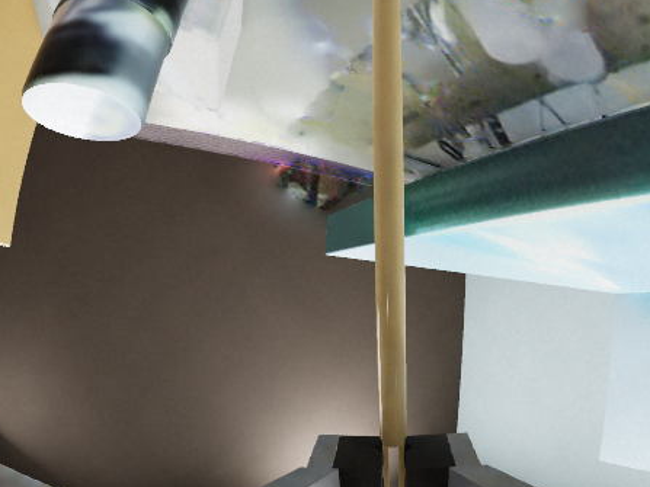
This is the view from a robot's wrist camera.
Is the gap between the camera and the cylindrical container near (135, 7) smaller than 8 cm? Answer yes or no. no
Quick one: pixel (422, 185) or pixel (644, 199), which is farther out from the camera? pixel (422, 185)
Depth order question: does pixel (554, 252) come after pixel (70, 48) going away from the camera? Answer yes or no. yes
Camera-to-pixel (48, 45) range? 13.2 cm
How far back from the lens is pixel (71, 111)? 15.6 cm
